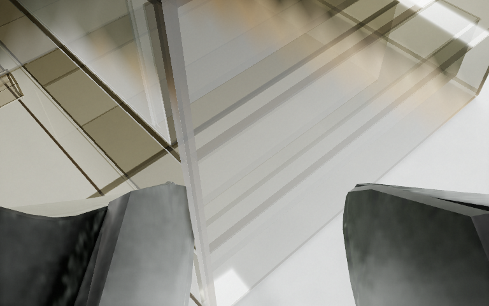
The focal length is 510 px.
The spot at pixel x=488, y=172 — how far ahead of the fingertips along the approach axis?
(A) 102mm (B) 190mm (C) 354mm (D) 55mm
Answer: (D) 55mm
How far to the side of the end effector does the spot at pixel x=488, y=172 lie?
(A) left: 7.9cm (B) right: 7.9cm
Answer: (B) right: 7.9cm
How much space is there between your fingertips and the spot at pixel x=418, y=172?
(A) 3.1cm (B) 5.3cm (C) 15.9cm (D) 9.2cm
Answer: (D) 9.2cm
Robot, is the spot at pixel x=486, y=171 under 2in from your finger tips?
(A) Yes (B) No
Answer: (B) No
